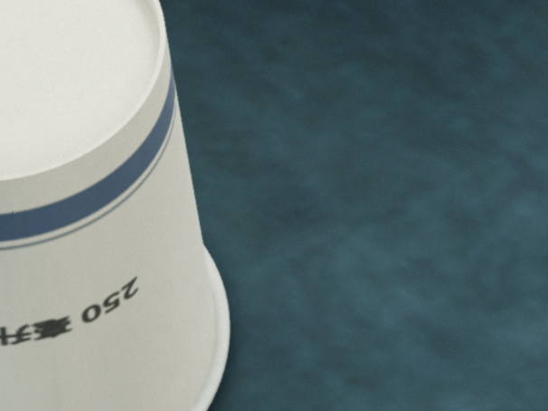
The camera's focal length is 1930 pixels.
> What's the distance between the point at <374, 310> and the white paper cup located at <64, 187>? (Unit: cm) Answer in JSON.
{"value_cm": 10.1}
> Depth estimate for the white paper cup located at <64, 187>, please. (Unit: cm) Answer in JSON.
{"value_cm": 27.8}
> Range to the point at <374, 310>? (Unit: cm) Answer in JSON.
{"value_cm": 36.4}
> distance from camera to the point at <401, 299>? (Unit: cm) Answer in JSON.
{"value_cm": 36.5}
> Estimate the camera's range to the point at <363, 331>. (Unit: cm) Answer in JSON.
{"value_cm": 36.1}
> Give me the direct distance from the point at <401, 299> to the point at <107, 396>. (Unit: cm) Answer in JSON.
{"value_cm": 7.0}
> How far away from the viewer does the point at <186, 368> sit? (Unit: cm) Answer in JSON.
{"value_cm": 33.8}
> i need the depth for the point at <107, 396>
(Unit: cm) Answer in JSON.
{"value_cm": 32.1}
